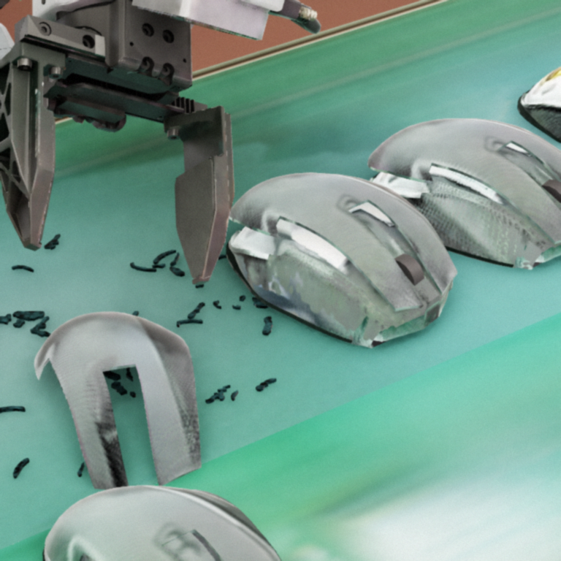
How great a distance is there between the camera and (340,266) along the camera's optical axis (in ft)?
2.62

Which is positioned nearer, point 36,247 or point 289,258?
point 36,247

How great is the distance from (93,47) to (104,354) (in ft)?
0.42

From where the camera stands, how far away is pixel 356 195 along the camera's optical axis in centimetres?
81.7

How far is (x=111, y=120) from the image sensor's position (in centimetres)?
76.4

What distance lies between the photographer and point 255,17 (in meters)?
0.69

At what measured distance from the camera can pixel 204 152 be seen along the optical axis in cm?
76.3

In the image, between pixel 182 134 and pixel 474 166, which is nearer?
pixel 182 134

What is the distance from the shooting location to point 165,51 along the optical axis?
72.4 cm

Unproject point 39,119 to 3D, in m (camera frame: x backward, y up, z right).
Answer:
(-0.694, 0.063, -0.094)

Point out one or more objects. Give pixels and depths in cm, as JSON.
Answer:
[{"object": "grey mouse shell", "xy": [77, 375], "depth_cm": 74.3}]

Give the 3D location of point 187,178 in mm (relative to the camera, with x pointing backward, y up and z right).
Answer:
(-759, 43, -40)

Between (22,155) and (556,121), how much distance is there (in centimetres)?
35.0

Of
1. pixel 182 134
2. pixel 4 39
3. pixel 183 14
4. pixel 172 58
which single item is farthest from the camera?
pixel 4 39

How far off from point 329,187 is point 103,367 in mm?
147

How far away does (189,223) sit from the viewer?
75.2 centimetres

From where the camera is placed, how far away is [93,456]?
0.72m

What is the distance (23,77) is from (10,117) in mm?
18
